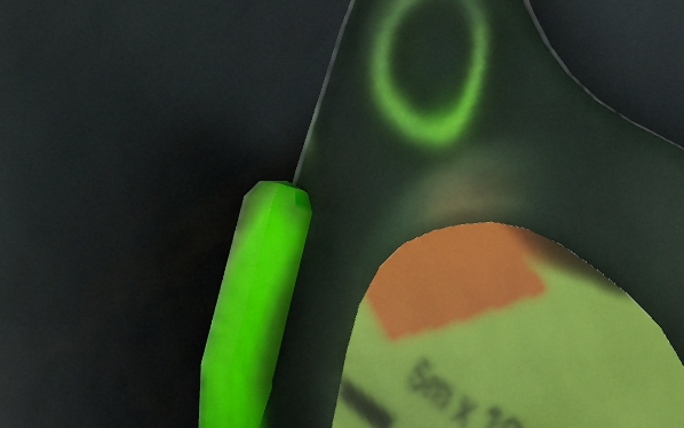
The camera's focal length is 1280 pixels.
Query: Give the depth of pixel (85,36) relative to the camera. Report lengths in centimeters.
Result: 19.3 cm
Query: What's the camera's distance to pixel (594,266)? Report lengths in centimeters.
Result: 13.3 cm
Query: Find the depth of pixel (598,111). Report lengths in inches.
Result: 5.4 in
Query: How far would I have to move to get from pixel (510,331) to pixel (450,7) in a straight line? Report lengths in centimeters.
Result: 3.7 cm
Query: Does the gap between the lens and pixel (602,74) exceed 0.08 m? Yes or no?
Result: Yes
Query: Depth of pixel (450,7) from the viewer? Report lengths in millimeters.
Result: 142 mm
